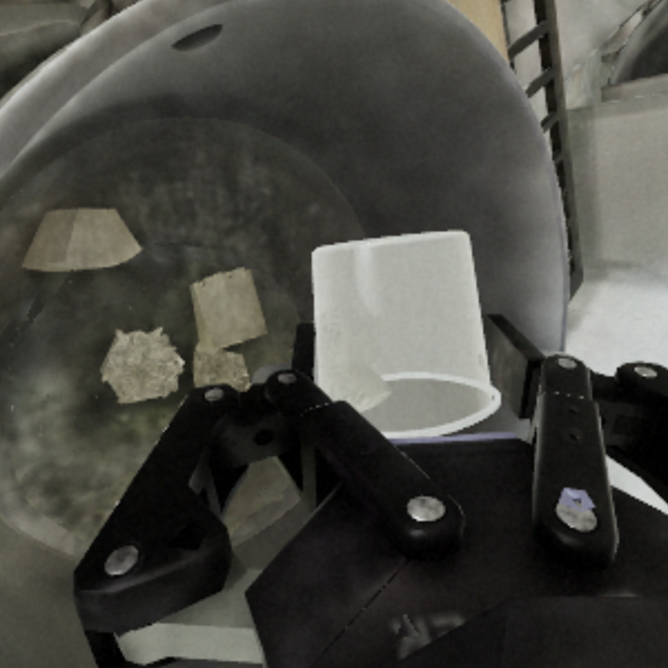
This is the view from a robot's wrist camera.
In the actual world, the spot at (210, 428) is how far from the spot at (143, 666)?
about 1.7 inches

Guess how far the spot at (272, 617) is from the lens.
about 2.6 inches

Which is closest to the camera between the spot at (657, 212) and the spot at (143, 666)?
the spot at (143, 666)

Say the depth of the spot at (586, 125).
about 17.4 inches

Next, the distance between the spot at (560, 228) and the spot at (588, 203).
about 16.7 inches

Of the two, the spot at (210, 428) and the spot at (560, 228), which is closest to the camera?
the spot at (210, 428)

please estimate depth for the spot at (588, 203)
about 19.4 inches

